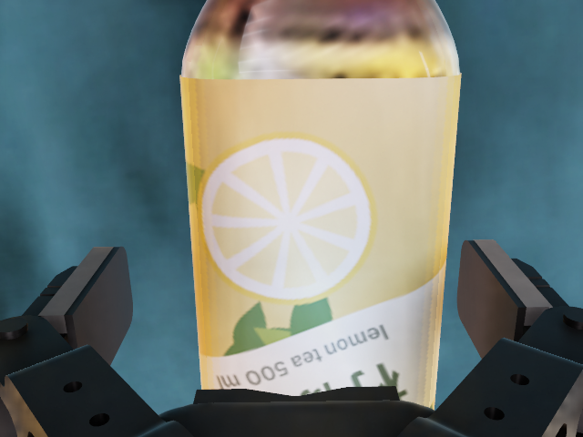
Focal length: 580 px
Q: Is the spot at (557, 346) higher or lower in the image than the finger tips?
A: lower
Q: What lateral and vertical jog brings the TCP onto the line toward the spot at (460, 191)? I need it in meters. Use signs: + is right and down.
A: [0.051, -0.012]
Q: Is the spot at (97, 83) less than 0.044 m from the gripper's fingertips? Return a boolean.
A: false
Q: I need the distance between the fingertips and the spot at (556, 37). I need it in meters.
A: 0.098
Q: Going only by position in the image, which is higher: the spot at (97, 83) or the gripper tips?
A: the spot at (97, 83)
